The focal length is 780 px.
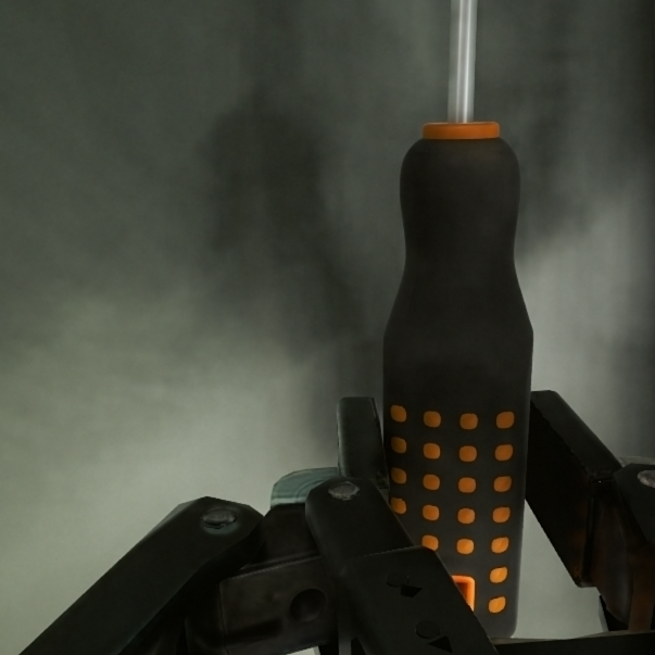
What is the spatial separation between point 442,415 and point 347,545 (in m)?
0.042

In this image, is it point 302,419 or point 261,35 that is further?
point 302,419

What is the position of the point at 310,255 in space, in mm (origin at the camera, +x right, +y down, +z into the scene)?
(-4, -17, 189)

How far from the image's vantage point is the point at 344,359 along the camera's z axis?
0.196m

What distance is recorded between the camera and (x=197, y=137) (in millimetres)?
180

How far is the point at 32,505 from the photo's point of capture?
202 millimetres

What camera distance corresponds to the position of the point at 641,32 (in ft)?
0.588

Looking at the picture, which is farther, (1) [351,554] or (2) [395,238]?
(2) [395,238]

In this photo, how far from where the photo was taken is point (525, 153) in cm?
18.5

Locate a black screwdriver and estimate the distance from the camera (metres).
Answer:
(461,196), 0.130 metres

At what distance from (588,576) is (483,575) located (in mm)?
23

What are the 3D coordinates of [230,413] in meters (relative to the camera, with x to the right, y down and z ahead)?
(-0.024, 0.022, 0.198)

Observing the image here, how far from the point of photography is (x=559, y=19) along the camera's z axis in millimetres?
177

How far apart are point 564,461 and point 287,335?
0.080 m

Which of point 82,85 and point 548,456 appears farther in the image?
point 82,85

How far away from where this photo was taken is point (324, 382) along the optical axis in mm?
198

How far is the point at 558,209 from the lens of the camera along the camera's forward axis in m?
0.189

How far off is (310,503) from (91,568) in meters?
0.117
